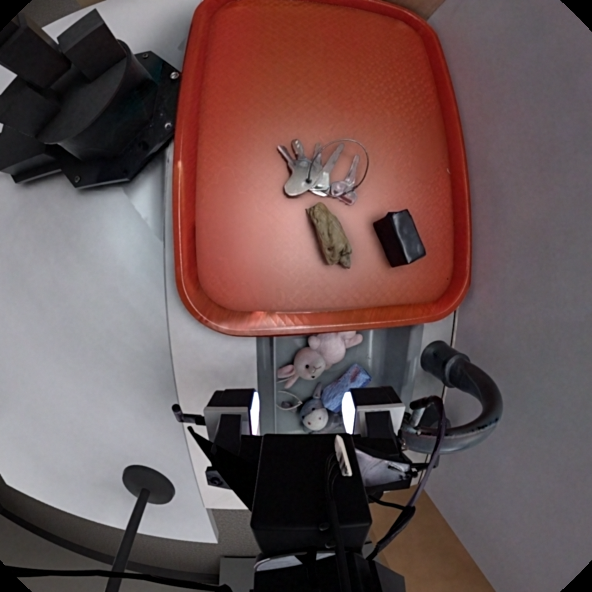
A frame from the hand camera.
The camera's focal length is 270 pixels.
Is the black box-shaped pouch at (409, 243) on the left or right of the gripper as seen in the photo? right
Is the pink plush rabbit at (336, 347) on the left or right of the gripper as seen in the photo? right
Is the point at (384, 151) on the left or right of the gripper as seen in the photo? right
Is the point at (96, 280) on the left or right of the gripper as seen in the photo? left
Is the point at (28, 186) on the left or right of the gripper as seen in the photo? left
How far must the end effector move forward until its tips are level with the black box-shaped pouch at (409, 243) in inches? Round it. Digits only. 3
Determine the vertical component, in the gripper camera image, of the black box-shaped pouch at (409, 243)'s offset from the gripper's pointing line. Use inches. Round it. up by 4
Does the TCP fall short of the pink plush rabbit at (336, 347) after 7.4 in along its heading? True or false? false
